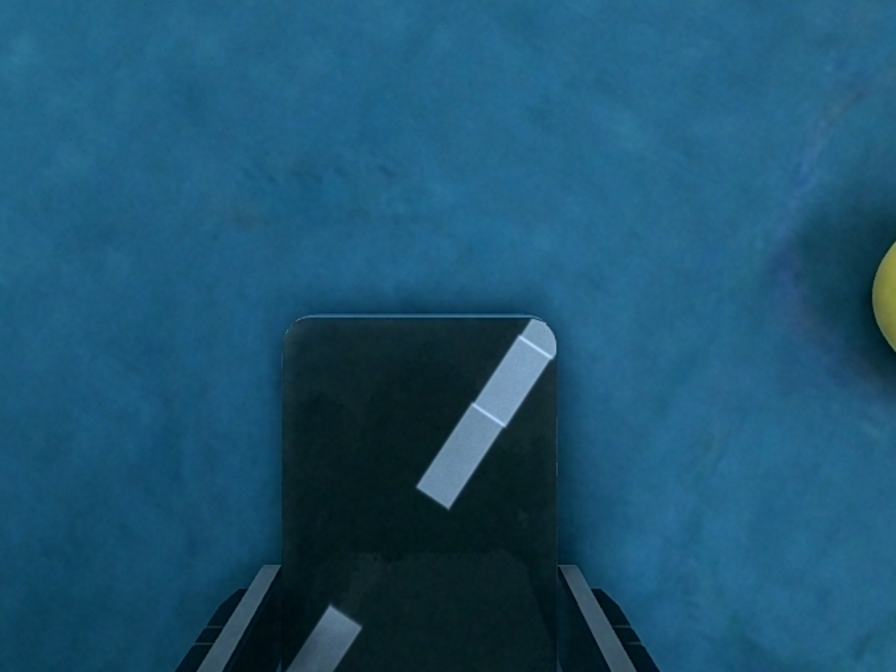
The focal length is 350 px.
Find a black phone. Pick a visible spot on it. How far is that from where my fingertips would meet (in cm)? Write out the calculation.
Where the fingertips would meet: pixel (420, 590), depth ~ 10.0 cm
Black phone: pixel (460, 442), depth ~ 9.1 cm
Ahead = object depth - fingertip depth = 9.1 - 10.0 = -0.9 cm
Right of the fingertips ~ 1.1 cm
Down from the fingertips ~ -4.7 cm
Straight-line distance = sqrt(ahead**2 + right**2 + down**2) = sqrt((-0.9)**2 + 1.1**2 + (-4.7)**2) = 4.9 cm
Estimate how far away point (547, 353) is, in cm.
9.1
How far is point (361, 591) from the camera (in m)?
0.090
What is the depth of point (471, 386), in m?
0.091
